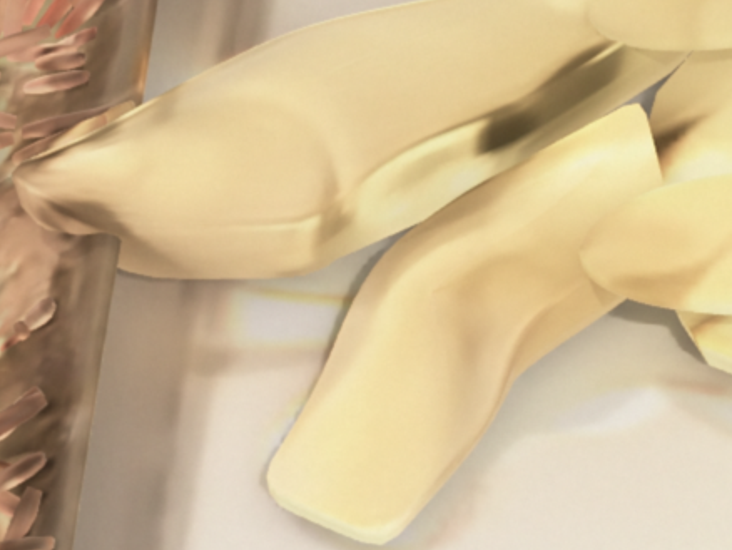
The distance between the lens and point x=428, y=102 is 26 inches.
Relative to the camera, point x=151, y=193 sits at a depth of 25 inches.
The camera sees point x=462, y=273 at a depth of 25 inches.
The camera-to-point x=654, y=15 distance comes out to 26 inches.
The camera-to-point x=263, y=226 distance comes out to 25 inches.
